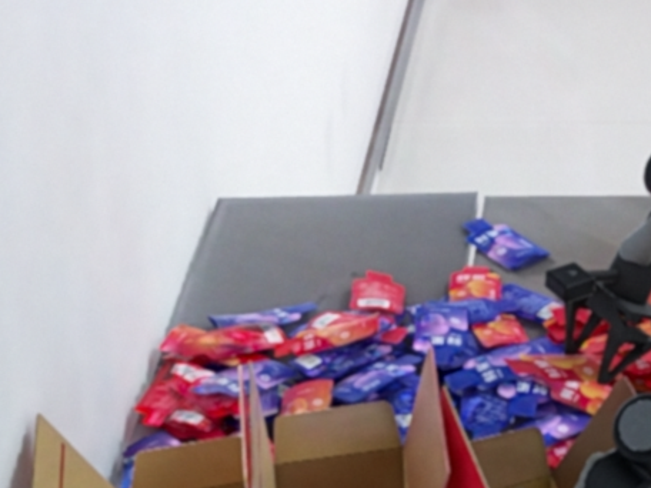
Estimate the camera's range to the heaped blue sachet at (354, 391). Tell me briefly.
The heaped blue sachet at (354, 391) lies at roughly 3.15 m from the camera.

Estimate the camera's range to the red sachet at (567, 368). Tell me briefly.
The red sachet at (567, 368) lies at roughly 2.93 m from the camera.

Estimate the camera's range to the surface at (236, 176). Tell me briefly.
The surface at (236, 176) lies at roughly 3.91 m from the camera.

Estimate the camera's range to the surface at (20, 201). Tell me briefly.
The surface at (20, 201) lies at roughly 2.73 m from the camera.

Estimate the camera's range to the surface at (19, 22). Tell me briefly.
The surface at (19, 22) lies at roughly 2.72 m from the camera.

